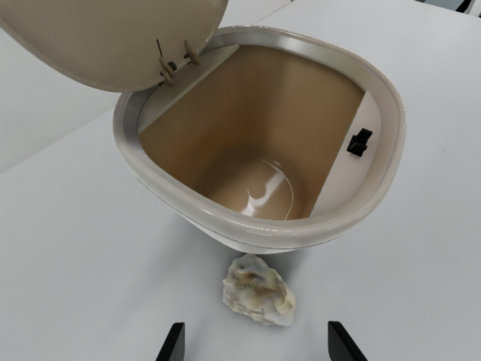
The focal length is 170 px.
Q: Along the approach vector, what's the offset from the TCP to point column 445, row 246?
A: About 6.6 centimeters along the axis.
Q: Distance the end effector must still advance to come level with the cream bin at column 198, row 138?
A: 5.1 centimeters forward.
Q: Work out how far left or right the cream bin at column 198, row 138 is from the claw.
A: 5.2 centimeters to the left.
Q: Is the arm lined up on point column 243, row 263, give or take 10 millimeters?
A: no
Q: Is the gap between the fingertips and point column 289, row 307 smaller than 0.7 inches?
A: no
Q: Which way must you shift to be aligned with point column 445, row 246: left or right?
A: For point column 445, row 246, it's right.
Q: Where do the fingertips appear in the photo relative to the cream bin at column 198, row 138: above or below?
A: In the photo, the fingertips are below the cream bin at column 198, row 138.
